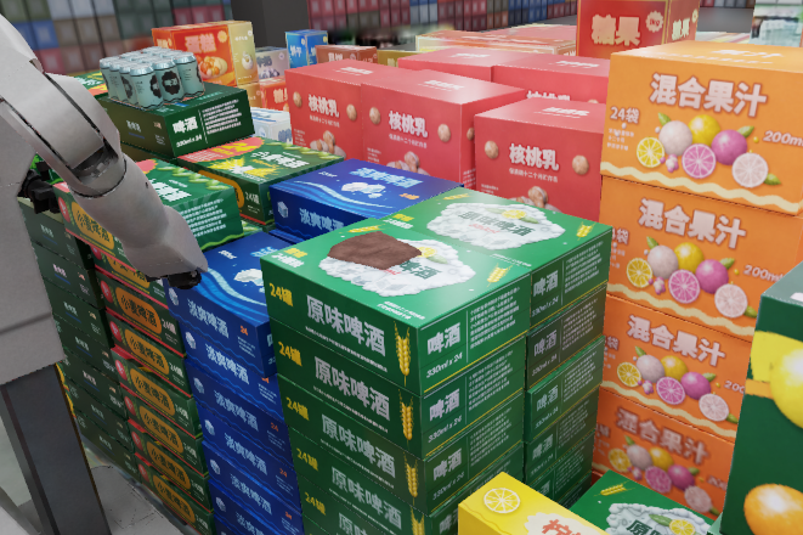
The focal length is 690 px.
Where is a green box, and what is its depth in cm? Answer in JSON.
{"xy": [454, 327], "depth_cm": 106.1}
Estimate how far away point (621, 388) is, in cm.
162.4
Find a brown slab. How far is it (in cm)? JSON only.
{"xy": [382, 257], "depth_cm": 120.8}
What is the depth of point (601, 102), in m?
1.688
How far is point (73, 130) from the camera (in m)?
0.897
